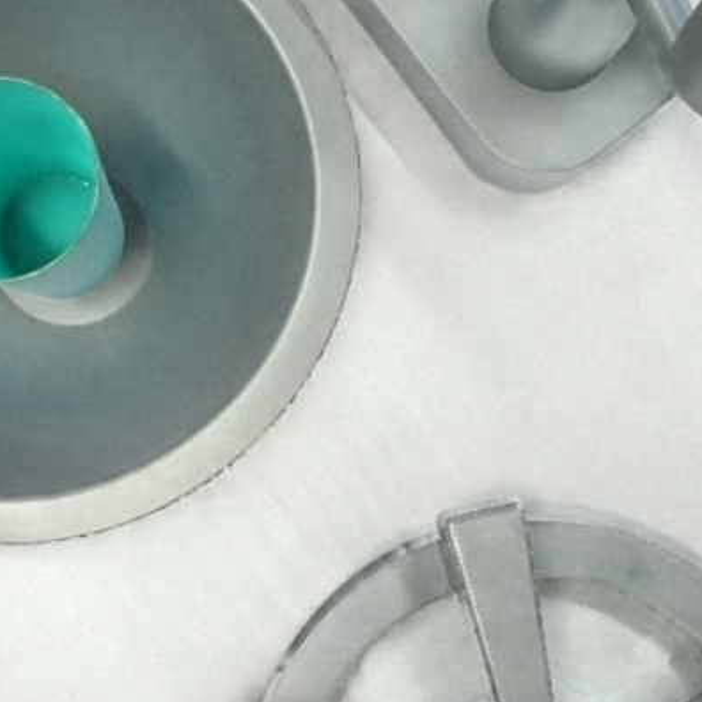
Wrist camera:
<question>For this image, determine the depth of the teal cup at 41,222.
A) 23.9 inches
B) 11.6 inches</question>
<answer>B</answer>
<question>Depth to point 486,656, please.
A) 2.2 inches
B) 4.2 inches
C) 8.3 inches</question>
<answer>C</answer>
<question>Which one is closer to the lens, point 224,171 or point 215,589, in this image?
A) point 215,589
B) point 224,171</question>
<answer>A</answer>
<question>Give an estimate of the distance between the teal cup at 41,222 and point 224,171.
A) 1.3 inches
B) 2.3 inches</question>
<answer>B</answer>
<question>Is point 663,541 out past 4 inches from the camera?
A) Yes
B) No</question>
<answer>A</answer>
